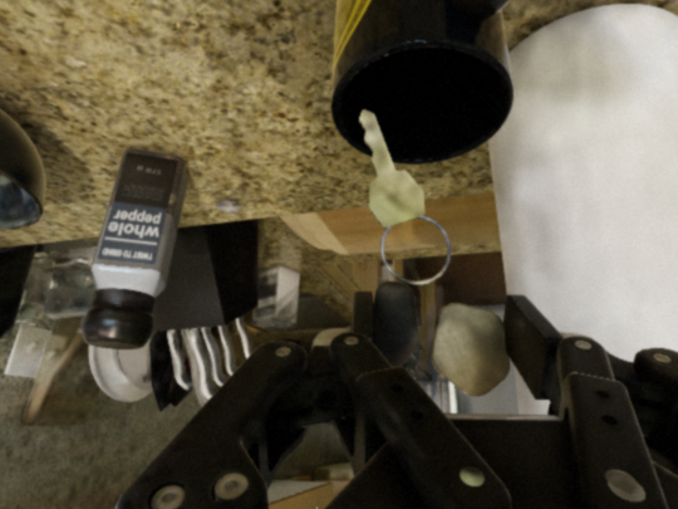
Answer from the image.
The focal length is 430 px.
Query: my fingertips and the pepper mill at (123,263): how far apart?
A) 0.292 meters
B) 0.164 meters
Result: A) 0.292 meters
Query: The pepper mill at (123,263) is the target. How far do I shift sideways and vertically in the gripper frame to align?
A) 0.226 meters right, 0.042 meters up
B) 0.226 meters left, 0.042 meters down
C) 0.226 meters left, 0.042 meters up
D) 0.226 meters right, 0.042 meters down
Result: B) 0.226 meters left, 0.042 meters down
